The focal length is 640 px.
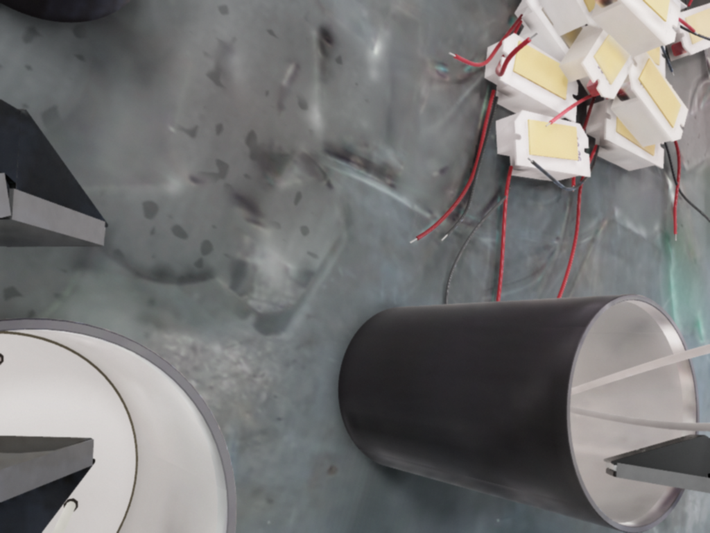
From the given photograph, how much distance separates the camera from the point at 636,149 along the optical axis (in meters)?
0.56

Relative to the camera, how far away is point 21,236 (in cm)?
14.2

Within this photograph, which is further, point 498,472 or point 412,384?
point 412,384

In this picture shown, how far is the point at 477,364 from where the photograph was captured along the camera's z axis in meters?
0.30

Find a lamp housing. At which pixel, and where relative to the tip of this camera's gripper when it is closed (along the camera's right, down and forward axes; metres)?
(504, 409), offset (0.141, 0.045, 0.125)

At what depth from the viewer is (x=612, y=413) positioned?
349mm

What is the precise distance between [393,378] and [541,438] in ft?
0.33

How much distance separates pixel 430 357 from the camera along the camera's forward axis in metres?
0.33

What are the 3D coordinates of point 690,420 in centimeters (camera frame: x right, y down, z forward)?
(16.6, 7.6, 31.4)

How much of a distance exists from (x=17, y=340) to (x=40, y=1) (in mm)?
169

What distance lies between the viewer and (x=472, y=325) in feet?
1.06

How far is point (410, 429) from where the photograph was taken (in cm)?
33.7

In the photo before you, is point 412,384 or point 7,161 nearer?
point 7,161

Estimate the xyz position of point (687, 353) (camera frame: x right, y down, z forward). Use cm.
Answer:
(13.3, 3.5, 25.4)

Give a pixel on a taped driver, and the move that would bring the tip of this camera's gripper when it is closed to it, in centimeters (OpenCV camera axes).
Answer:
[600, 56], offset (26.2, -17.8, 32.7)

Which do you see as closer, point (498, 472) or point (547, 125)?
point (498, 472)

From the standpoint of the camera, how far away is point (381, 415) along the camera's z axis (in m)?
0.36

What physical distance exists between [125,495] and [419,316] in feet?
0.62

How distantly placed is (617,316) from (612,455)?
0.249ft
